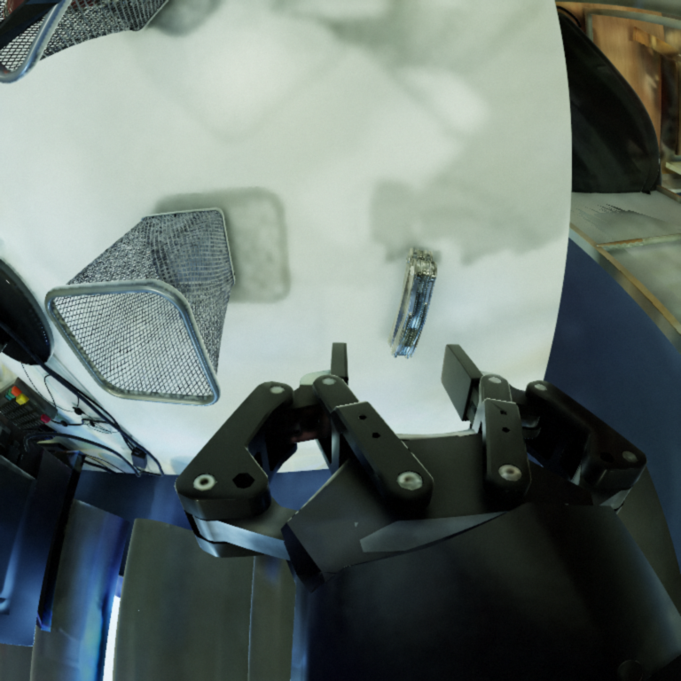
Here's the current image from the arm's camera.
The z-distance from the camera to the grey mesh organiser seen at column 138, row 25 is 11.0 centimeters.
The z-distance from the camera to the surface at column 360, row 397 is 39.0 centimeters.
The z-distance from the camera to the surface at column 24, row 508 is 28.3 centimeters.
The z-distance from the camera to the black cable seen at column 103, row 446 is 44.7 centimeters.
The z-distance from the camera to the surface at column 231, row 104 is 16.7 centimeters.
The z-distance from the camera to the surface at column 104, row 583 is 42.4 centimeters.
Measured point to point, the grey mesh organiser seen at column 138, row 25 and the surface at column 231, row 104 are 8.3 centimeters apart.
